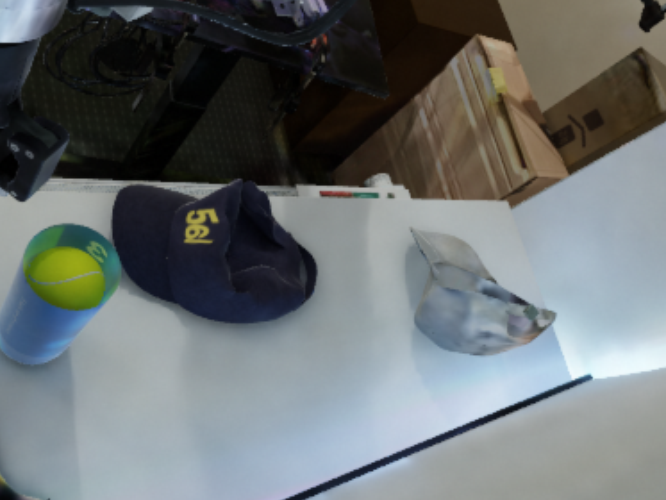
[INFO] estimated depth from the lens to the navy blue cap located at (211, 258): 0.70 m
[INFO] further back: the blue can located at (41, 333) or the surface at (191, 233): the surface at (191, 233)
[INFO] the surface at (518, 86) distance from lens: 1.54 m
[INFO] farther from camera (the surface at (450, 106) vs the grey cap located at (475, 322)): the surface at (450, 106)
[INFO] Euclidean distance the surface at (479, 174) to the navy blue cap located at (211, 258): 1.02 m
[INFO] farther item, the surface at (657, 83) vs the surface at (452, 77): the surface at (452, 77)
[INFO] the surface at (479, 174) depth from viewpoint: 1.56 m
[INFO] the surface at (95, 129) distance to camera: 1.65 m
